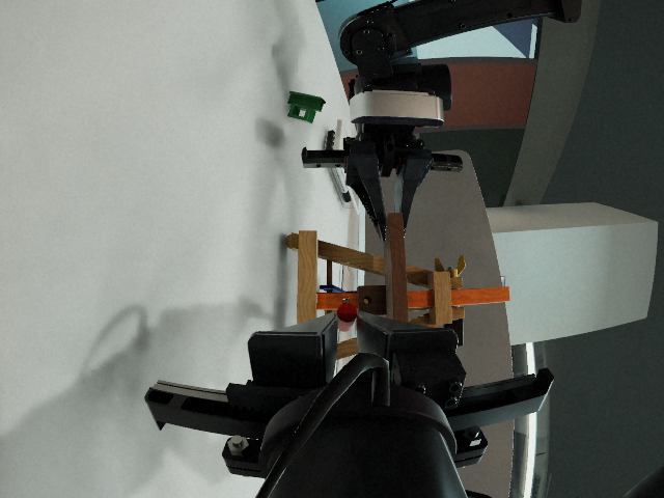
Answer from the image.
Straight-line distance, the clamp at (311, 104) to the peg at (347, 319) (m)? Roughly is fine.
about 0.27 metres
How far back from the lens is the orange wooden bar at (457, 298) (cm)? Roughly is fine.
about 27 centimetres
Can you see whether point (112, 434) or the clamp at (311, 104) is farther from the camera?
the clamp at (311, 104)
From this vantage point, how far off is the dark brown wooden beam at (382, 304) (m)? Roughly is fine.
about 0.26 metres
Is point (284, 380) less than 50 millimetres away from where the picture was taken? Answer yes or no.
no
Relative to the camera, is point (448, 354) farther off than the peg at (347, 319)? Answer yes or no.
no
